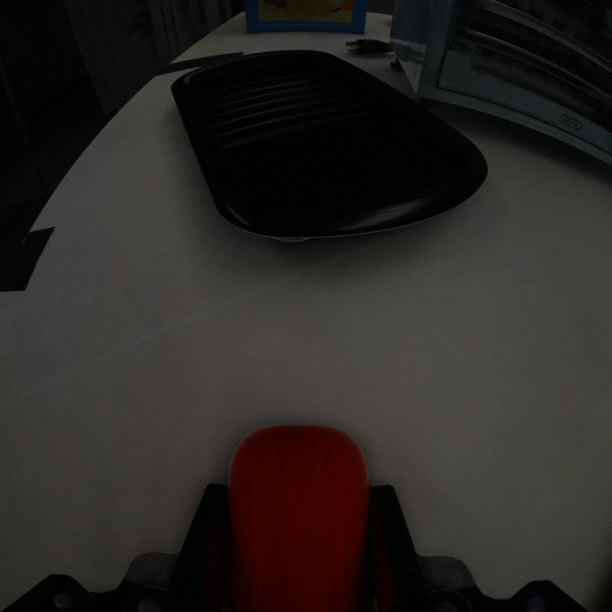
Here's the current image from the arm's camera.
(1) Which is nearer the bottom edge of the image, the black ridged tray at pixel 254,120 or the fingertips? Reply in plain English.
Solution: The fingertips are closer to the bottom edge than the black ridged tray at pixel 254,120.
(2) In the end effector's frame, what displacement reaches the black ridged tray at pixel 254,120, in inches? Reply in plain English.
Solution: Along the gripper's own axes, the black ridged tray at pixel 254,120 is offset from the fingertips by 1.4 inches to the left, 6.7 inches up and 5.9 inches forward.
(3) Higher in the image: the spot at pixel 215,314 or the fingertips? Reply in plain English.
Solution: The spot at pixel 215,314 is higher in the image.
